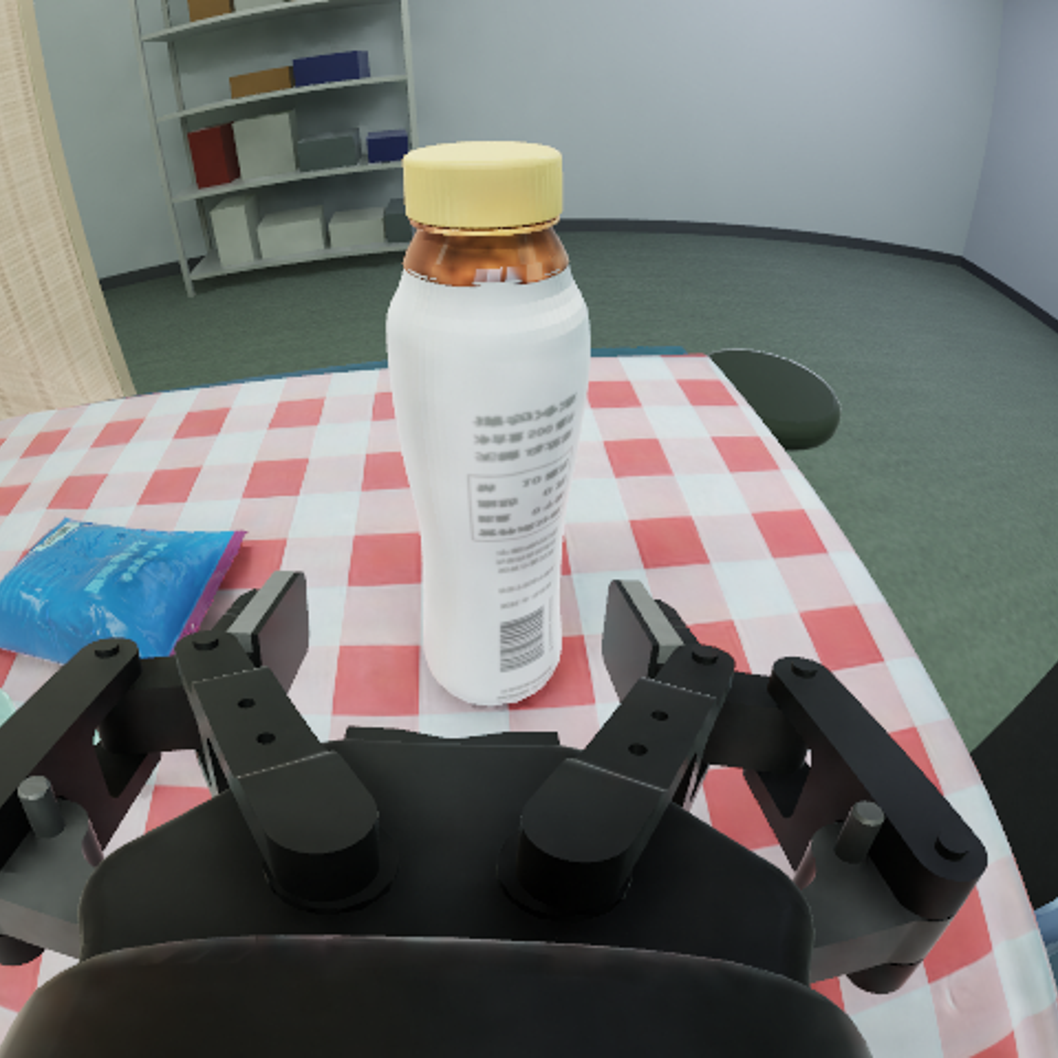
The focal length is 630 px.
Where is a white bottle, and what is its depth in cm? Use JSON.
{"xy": [519, 417], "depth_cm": 16.7}
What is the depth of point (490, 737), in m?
0.087
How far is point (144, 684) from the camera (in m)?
0.100
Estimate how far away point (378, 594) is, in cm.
32.7
